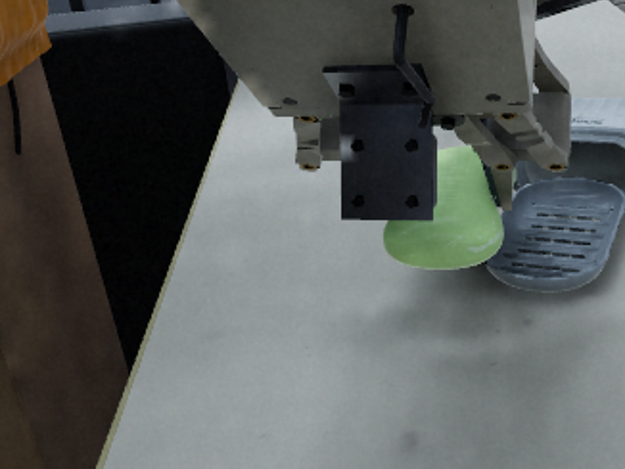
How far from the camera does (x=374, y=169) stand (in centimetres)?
23.1

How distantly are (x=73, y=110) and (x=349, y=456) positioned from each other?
1088 millimetres

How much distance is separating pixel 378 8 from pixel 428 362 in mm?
161

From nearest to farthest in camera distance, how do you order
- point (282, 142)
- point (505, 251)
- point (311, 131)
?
point (311, 131) → point (505, 251) → point (282, 142)

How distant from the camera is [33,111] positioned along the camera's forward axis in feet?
2.938

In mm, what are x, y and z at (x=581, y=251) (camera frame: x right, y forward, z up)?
(125, 361, -8)

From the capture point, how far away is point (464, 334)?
32.1 centimetres

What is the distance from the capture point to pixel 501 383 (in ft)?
0.948

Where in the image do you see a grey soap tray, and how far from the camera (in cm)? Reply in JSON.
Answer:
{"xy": [578, 198], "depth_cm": 40.5}

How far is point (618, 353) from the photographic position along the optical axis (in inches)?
11.60

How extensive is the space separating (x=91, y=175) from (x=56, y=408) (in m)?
0.530

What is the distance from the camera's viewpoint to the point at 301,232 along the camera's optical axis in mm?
430

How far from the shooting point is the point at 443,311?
1.113 ft

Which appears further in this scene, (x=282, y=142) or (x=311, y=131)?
(x=282, y=142)

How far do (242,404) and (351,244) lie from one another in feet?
0.430

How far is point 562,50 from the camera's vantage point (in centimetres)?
70.7

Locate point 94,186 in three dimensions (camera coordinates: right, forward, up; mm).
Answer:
(-340, 1309, 76)
